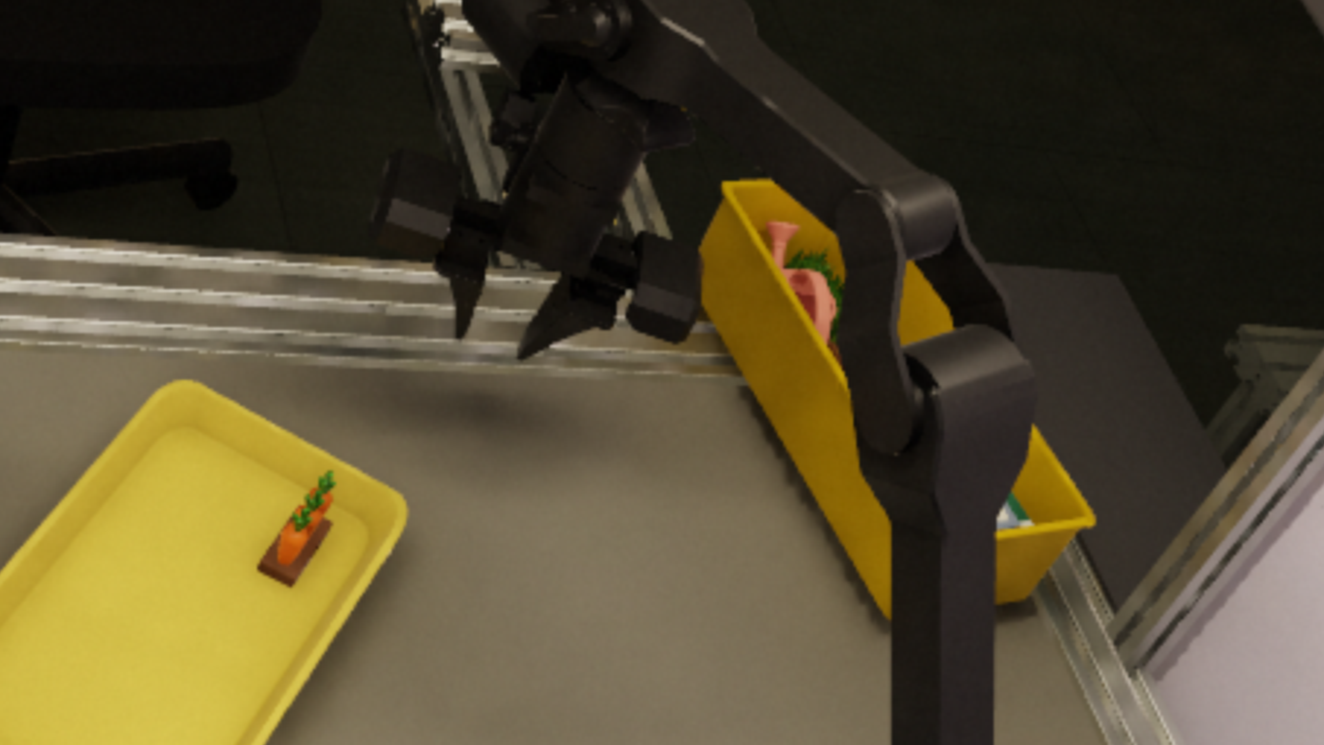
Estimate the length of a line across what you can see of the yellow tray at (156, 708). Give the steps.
Actual span ≈ 16.0 cm
Edges: (38, 528), (295, 695)
Span in the image = √((295 - 38)² + (695 - 528)²) = 306 px
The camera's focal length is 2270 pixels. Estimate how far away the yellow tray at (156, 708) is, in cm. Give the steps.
Depth = focal length · actual span / span in the image = 2270 · 16.0 / 306 = 118.7 cm
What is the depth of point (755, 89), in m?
1.085
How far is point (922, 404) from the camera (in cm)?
101.8
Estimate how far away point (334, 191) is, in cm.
268.2
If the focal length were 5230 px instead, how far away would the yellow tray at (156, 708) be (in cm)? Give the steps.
Depth = focal length · actual span / span in the image = 5230 · 16.0 / 306 = 273.5 cm
